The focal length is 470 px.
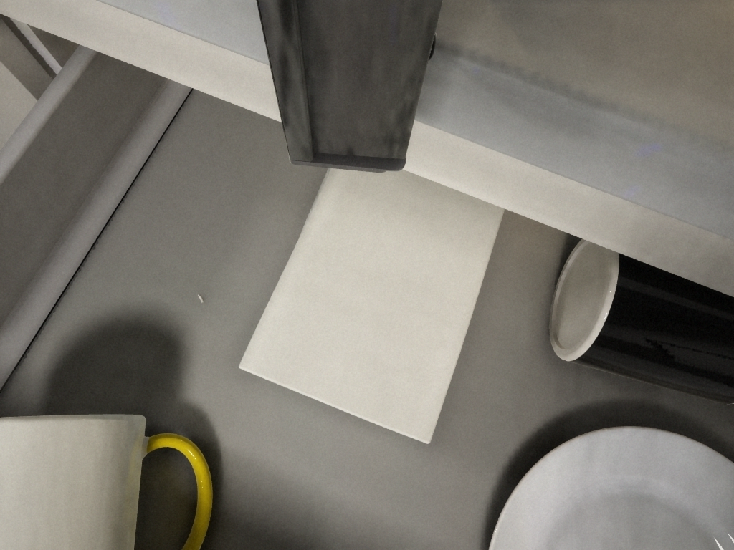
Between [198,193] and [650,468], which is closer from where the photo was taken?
[650,468]

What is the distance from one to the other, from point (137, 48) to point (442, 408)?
10.34 inches

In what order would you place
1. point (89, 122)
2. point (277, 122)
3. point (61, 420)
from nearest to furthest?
1. point (61, 420)
2. point (89, 122)
3. point (277, 122)

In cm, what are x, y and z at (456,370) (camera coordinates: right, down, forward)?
(5.7, 6.2, 30.6)

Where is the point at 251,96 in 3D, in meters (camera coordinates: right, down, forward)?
(-0.057, -0.089, 0.236)

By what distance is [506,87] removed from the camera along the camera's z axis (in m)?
0.135

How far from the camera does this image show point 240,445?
0.940ft

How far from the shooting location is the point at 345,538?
0.902 ft

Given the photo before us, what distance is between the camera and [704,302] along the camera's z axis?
0.242 meters

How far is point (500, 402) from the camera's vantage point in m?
0.301

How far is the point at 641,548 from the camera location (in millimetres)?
277

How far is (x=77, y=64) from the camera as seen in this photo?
28.0 centimetres

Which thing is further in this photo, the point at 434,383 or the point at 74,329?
the point at 74,329

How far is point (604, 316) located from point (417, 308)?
9.6cm

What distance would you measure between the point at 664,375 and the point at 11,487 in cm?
31.9

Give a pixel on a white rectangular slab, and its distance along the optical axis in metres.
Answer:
[370,267], 0.269 metres

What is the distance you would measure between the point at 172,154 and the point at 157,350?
0.141 meters

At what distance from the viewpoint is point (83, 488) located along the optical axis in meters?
0.215
